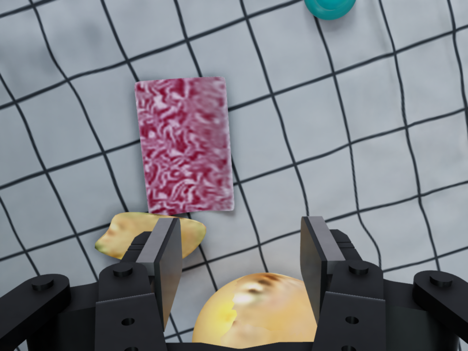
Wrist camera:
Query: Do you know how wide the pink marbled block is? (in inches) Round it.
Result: 2 inches
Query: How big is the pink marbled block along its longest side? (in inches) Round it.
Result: 3 inches
